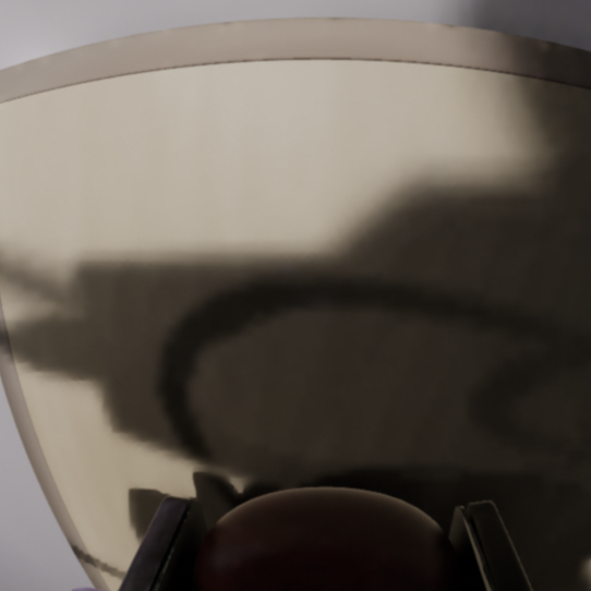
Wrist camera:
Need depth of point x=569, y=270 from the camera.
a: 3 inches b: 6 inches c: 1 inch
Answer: a
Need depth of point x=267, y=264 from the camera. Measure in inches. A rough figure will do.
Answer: 3 inches
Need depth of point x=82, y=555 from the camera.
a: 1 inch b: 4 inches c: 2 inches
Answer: b
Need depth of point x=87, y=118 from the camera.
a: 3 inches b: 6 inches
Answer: a
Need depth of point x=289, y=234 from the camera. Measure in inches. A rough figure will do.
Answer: 3 inches
